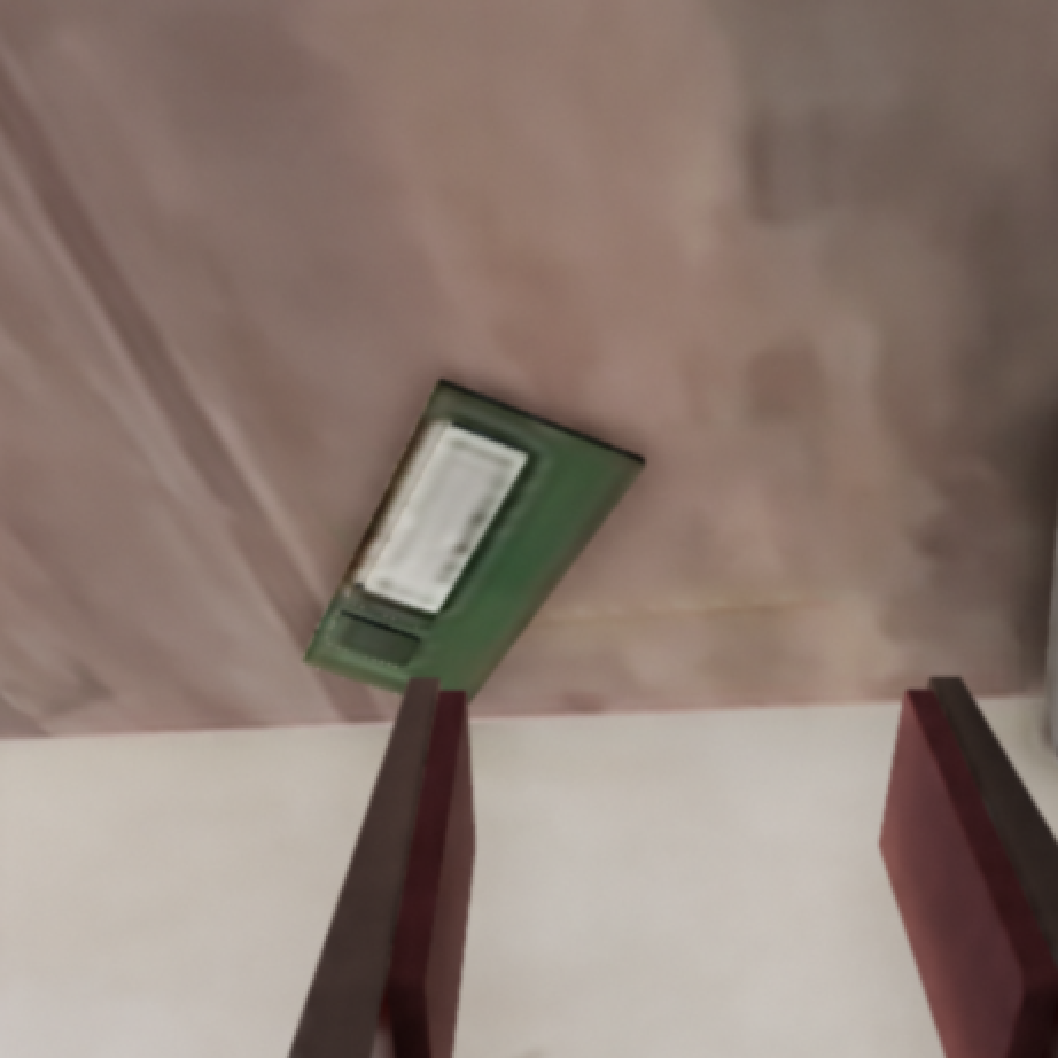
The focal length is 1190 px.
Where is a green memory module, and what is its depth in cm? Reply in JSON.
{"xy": [428, 607], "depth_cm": 18.6}
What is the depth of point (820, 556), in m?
0.172
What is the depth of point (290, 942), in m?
0.193
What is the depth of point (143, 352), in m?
0.157
